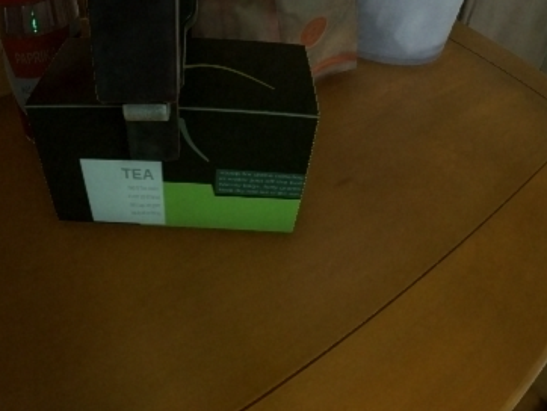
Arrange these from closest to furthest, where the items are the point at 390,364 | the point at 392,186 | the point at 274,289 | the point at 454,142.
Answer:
the point at 390,364, the point at 274,289, the point at 392,186, the point at 454,142

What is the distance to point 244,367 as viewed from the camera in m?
0.199

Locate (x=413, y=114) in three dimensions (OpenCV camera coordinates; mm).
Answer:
(113, -74, 359)

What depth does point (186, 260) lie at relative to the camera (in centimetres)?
23.6

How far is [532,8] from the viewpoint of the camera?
840 millimetres

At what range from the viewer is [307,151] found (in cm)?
21.4

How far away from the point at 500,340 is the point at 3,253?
0.275 m

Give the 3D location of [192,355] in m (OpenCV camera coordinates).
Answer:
(-0.036, 0.068, 0.199)

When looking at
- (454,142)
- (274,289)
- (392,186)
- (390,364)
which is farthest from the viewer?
(454,142)

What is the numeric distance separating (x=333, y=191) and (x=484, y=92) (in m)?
0.229

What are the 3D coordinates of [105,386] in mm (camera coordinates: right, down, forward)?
(-73, 79, 183)

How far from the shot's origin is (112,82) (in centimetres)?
13.8

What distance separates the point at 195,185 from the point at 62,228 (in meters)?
0.083

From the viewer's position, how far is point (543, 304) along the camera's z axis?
0.243 m

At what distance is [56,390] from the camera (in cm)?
17.7

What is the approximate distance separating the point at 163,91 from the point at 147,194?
98 millimetres

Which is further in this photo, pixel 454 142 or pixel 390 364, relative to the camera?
pixel 454 142

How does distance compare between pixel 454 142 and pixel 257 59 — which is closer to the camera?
pixel 257 59

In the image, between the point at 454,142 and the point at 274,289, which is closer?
the point at 274,289

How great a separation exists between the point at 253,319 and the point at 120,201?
9.2 cm

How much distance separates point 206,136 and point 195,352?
0.098 metres

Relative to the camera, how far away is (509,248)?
0.271 meters

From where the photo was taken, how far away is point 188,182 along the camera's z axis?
22.5 cm
